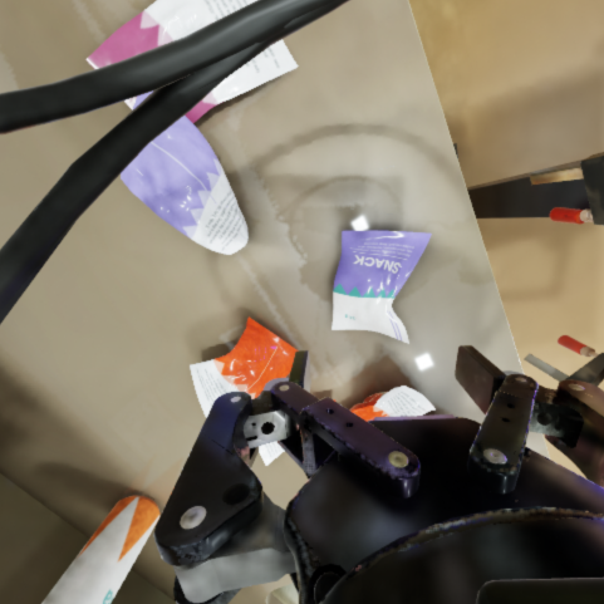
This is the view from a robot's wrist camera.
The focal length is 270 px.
The image puts point x=566, y=137 at a depth of 954mm.
Straight-line distance, point x=279, y=593 to point x=566, y=137: 1599mm.
The nearer to the camera, of point x=65, y=598 and point x=580, y=578, is point x=580, y=578.
In camera coordinates, point x=239, y=140 has a depth of 241mm.
Of point x=436, y=34 and point x=279, y=593, the camera is farther from point x=436, y=34.
Point x=436, y=34 and point x=580, y=578 are 1344mm apart.
